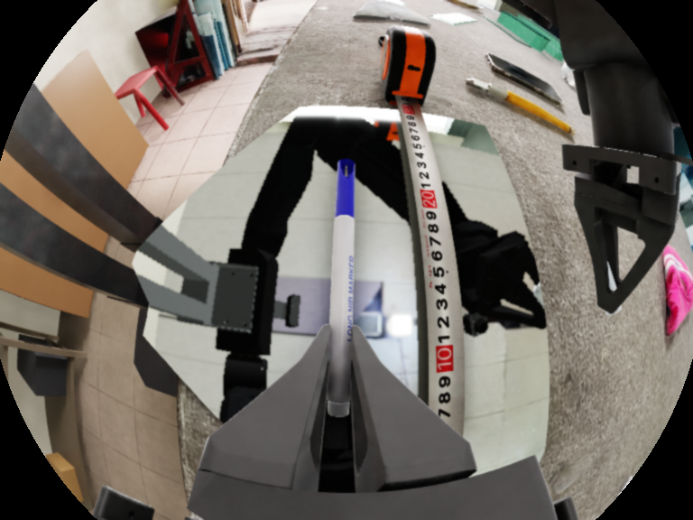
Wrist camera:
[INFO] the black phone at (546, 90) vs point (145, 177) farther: point (145, 177)
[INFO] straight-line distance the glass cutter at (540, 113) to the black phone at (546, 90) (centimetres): 12.5
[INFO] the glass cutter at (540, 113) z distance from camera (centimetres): 21.1
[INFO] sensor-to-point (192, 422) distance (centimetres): 10.3
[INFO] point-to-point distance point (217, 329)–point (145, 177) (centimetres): 156.6
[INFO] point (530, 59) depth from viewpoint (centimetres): 33.4
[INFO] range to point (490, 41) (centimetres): 33.0
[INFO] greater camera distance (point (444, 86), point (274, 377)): point (444, 86)
